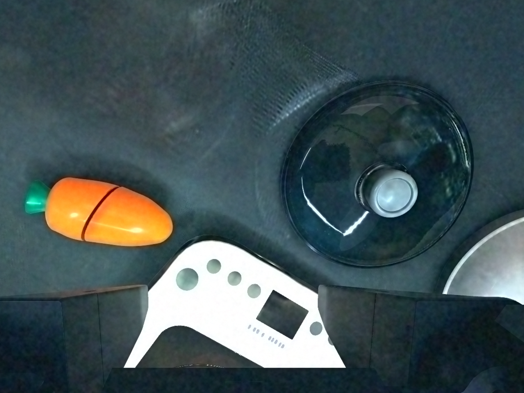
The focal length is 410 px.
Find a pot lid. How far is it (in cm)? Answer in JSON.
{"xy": [414, 156], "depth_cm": 23.1}
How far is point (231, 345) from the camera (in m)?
0.248
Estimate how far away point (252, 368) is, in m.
0.075
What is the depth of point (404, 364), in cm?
10.6
